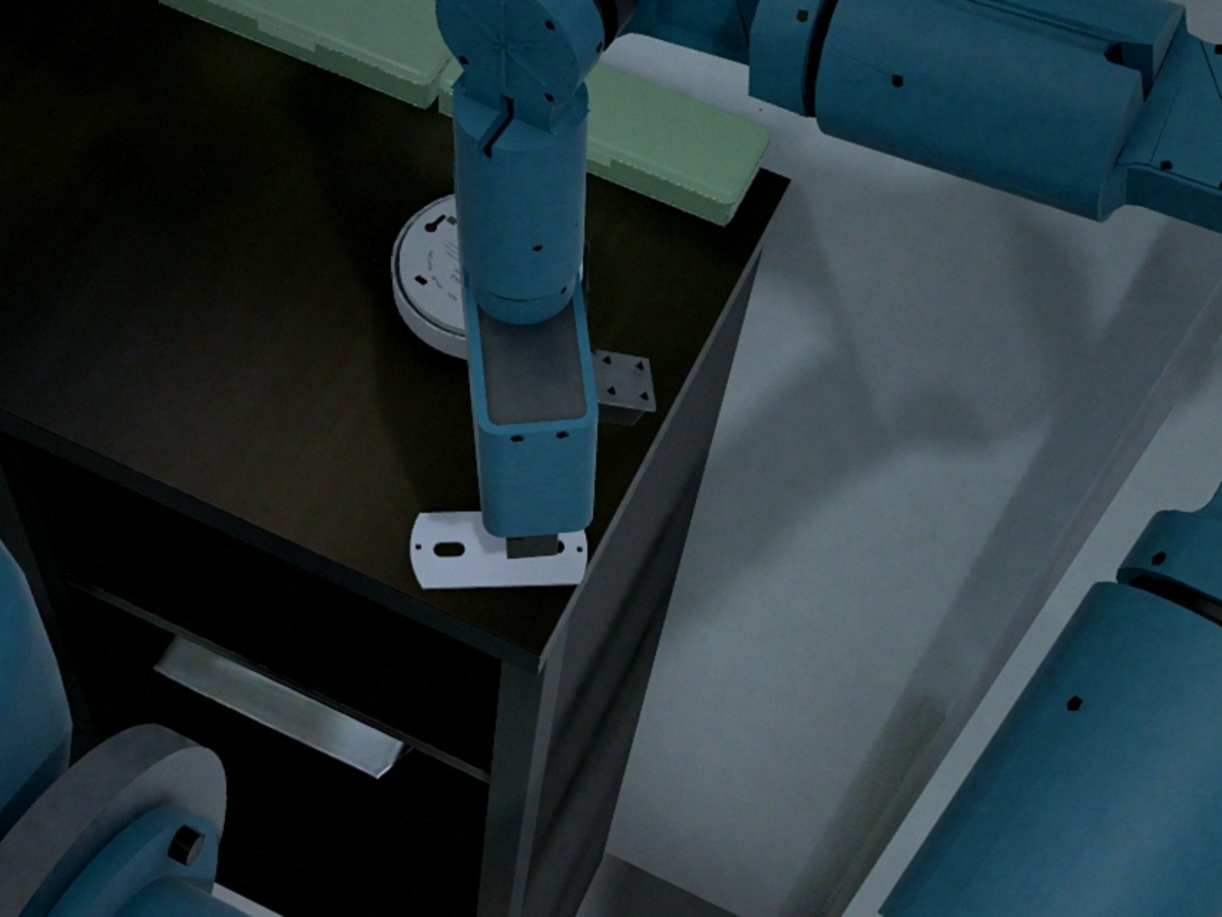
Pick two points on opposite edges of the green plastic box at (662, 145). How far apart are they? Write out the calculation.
Real size ≈ 6.2 cm
Edges: (643, 194), (683, 94)
Apparent size = √((683 − 643)² + (194 − 94)²) = 108 px
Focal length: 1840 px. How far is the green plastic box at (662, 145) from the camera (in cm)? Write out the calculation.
Distance from the camera = focal length × real size / apparent size = 1840 × 6.2 / 108 = 105.6 cm
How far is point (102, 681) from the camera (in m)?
1.801
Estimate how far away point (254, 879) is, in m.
1.703
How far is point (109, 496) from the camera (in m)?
1.228
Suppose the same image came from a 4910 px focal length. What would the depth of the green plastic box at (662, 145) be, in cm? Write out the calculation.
Distance from the camera = focal length × real size / apparent size = 4910 × 6.2 / 108 = 281.9 cm
